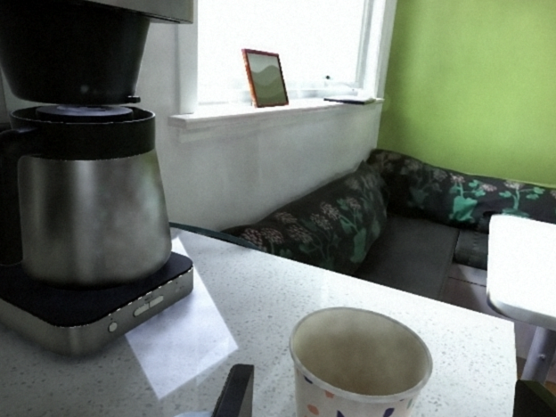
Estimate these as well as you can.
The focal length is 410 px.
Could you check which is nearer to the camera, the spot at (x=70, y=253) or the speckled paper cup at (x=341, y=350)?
The speckled paper cup at (x=341, y=350).
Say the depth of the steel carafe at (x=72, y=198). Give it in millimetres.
397 mm.
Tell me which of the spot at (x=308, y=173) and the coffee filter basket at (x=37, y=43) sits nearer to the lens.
The coffee filter basket at (x=37, y=43).
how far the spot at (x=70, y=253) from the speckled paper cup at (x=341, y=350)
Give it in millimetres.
274 mm.
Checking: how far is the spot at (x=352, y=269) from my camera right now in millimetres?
1392 mm.
